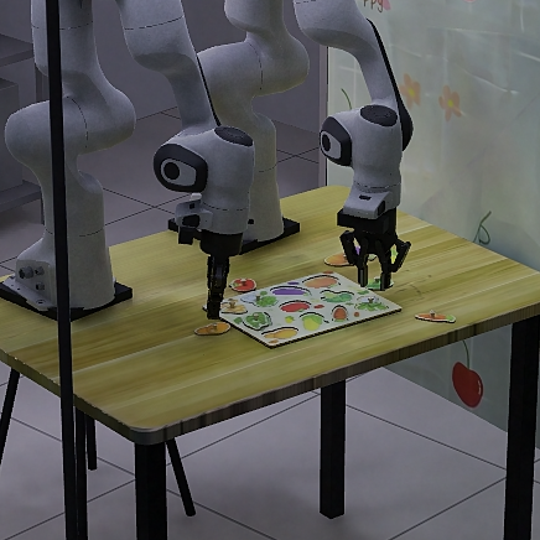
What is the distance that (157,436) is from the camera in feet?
13.209

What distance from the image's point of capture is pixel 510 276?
4.628 metres

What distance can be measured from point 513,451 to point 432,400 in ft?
3.662

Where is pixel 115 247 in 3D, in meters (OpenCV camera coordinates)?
(-0.304, -0.045, 4.771)

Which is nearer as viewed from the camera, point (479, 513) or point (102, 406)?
point (102, 406)

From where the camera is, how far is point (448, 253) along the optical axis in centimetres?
473.9

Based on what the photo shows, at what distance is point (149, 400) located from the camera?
412.6cm

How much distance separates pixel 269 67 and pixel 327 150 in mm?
300

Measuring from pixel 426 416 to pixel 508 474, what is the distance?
3.305 feet

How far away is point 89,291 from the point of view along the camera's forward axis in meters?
4.443

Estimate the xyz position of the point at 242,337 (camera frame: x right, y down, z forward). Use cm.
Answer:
(-5.0, 12.2, 436.8)

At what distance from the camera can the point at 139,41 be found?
419.9 centimetres

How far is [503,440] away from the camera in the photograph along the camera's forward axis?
5.631 m

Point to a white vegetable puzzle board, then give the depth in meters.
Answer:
(312, 294), 4.533 meters

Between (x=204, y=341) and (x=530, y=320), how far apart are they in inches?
26.02

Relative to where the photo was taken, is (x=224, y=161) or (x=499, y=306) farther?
(x=499, y=306)

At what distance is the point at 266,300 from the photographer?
4503mm
